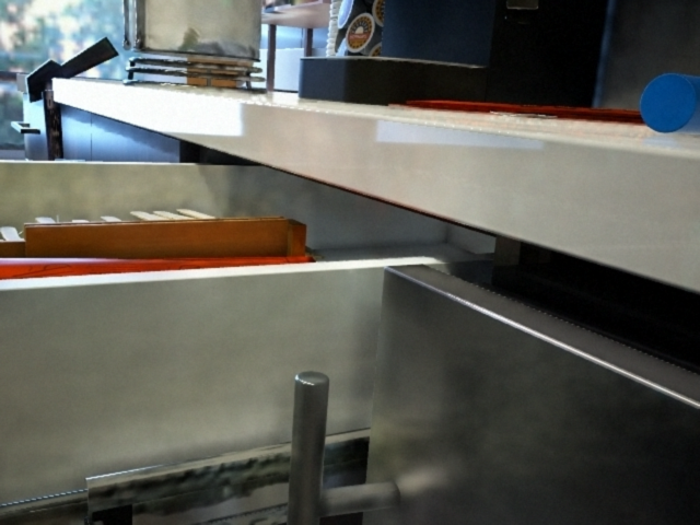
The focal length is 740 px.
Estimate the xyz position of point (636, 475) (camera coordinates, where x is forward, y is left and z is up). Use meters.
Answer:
(0.178, -0.068, -0.051)

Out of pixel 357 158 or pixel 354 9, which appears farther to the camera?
pixel 354 9

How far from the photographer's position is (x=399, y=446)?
26.9 cm

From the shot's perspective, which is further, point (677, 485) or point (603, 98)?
point (603, 98)

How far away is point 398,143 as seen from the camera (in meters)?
0.34

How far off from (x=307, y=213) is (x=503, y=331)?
0.51 m

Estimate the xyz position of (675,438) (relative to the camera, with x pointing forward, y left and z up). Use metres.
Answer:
(0.168, -0.073, -0.040)

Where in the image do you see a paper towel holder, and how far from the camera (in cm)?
(233, 68), 81.3 cm

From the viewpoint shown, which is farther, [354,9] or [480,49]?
[354,9]

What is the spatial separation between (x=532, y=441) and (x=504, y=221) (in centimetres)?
9.8

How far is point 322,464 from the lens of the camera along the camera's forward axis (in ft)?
0.84

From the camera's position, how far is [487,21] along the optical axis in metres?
0.67

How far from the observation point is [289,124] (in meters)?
0.45

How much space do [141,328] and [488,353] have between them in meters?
0.13

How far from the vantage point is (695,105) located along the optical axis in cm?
36.4

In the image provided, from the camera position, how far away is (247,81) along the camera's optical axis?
0.83 m

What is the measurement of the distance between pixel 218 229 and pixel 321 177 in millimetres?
106

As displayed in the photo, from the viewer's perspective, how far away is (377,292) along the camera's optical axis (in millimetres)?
324
